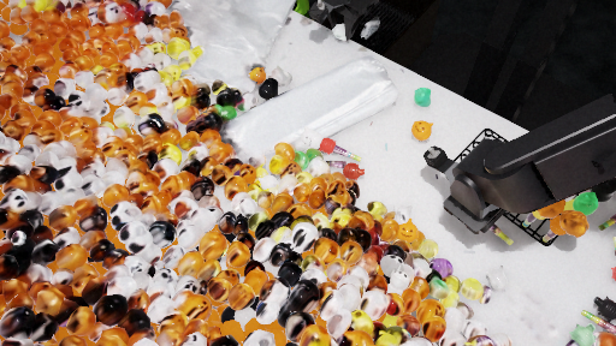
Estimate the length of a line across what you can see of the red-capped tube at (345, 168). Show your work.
Physical size ≈ 5.7 cm
Edges: (331, 161), (360, 175)
Size in the image = √((360 − 331)² + (175 − 161)²) = 32 px
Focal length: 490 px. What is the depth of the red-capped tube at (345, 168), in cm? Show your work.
Depth = focal length × physical size / size in the image = 490 × 5.7 / 32 = 87.3 cm
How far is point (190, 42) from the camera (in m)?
1.01
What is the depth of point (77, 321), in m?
0.63
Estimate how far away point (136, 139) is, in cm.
86.4
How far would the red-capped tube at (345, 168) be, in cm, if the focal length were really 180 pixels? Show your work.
Depth = focal length × physical size / size in the image = 180 × 5.7 / 32 = 32.1 cm
